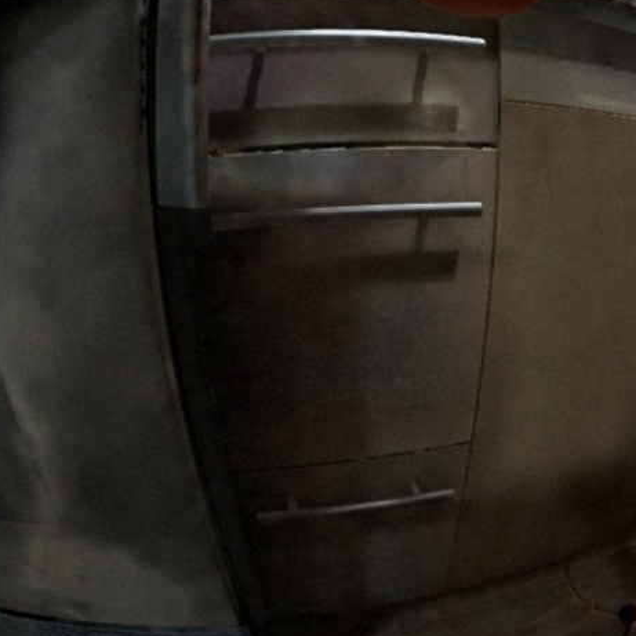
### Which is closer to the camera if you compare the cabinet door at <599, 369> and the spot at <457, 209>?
The spot at <457, 209> is the nearer one.

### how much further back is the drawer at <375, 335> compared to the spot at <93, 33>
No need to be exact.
By about 19 centimetres.

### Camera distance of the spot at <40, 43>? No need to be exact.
Roughly 19 centimetres from the viewpoint.

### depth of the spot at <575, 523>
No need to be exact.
It's about 53 centimetres away.

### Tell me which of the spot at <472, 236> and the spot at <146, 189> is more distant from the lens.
The spot at <472, 236> is more distant.

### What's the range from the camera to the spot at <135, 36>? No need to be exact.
Approximately 20 centimetres.

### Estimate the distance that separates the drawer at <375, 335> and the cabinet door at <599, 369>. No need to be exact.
Estimated: 26 centimetres.

